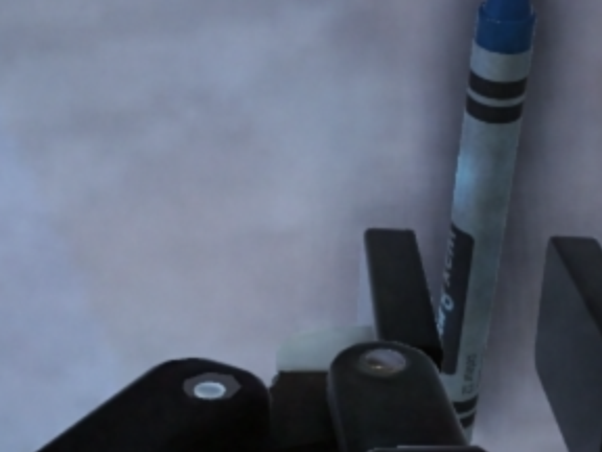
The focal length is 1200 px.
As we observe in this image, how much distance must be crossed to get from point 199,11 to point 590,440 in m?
0.077

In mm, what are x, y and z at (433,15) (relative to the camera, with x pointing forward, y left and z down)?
(166, -18, -29)

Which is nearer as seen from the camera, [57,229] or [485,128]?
[485,128]

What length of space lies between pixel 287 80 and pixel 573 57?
41 millimetres

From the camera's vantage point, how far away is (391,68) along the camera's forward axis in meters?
0.171

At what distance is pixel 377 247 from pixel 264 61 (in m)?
0.032

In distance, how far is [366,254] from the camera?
0.529ft

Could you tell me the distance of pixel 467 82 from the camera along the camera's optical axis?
0.563ft

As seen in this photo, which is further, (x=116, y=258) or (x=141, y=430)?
(x=116, y=258)

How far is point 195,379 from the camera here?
123mm

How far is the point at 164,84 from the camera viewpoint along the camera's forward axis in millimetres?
173

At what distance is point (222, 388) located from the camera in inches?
4.79

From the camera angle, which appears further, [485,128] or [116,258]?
[116,258]

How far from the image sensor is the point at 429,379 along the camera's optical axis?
0.124 metres

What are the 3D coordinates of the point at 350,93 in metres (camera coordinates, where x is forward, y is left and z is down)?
(0.173, -0.007, -0.019)

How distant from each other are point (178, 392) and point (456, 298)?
75 mm

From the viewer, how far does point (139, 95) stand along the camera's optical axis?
17.4cm
